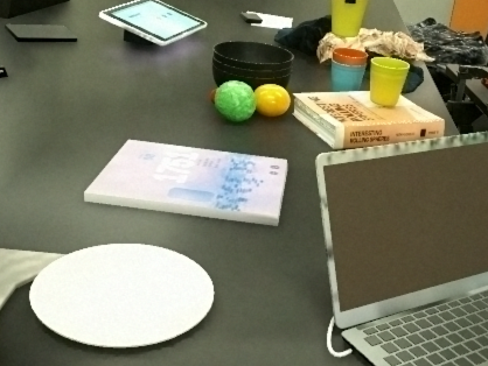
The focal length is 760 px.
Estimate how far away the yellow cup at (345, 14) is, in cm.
159.1
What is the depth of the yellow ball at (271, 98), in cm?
154.4
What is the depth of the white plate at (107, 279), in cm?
85.5
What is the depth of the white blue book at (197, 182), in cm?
118.0
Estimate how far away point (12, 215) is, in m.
1.04
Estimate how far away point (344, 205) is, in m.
0.85
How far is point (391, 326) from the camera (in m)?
0.87
